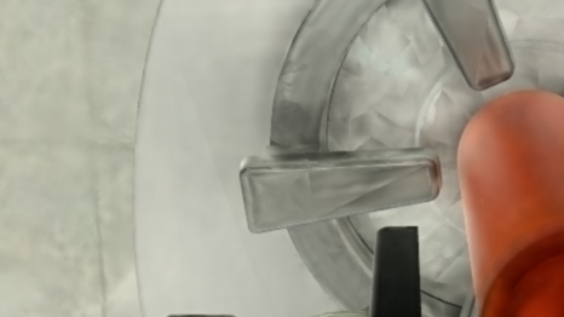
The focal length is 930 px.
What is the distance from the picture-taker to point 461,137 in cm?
22.8

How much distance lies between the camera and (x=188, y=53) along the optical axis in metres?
0.245

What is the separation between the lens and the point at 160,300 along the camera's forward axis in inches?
10.60

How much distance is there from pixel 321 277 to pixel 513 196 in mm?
91

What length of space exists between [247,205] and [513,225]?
0.085 m

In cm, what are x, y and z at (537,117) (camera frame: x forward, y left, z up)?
(20.1, -5.7, 0.9)

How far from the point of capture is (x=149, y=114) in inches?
9.90

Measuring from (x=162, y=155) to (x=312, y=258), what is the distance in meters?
0.049

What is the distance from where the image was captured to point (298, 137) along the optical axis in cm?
23.7

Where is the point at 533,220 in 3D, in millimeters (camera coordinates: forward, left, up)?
(154, -42, -11)

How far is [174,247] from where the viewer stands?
26.3cm

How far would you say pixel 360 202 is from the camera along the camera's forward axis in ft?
0.741

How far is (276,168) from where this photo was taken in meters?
0.225
